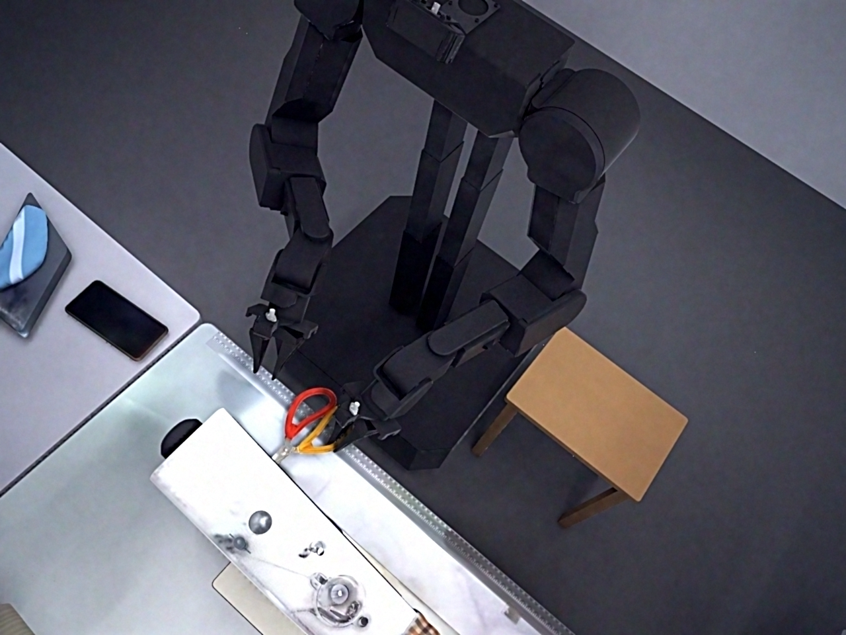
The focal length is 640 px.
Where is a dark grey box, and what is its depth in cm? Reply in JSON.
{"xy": [34, 289], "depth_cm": 107.3}
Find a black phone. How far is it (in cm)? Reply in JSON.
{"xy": [114, 315], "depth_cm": 109.1}
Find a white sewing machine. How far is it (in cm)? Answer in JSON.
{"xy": [274, 555], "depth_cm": 75.9}
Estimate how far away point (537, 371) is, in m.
1.500
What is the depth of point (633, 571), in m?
1.769
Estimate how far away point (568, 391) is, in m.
1.488
